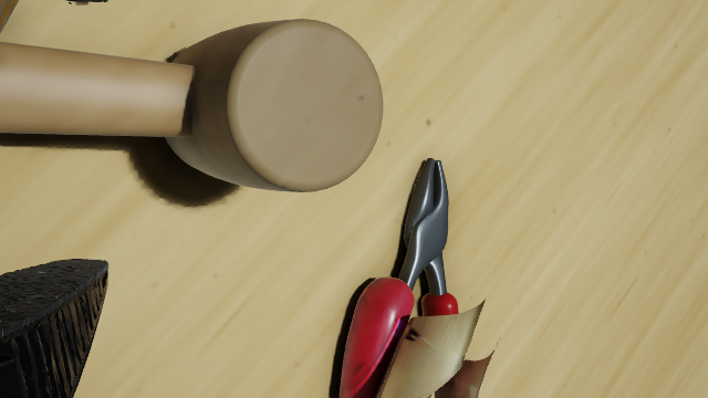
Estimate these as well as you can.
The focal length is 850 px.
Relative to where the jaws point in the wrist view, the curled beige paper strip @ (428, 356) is 9.0 centimetres down.
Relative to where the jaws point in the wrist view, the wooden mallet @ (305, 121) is 0.4 centimetres up.
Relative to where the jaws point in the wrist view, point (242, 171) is 1.2 centimetres down.
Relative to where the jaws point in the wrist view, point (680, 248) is 6.8 centimetres down.
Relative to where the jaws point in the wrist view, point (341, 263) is 5.7 centimetres down.
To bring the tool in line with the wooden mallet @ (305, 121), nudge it right.
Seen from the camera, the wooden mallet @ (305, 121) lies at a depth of 26.5 centimetres.
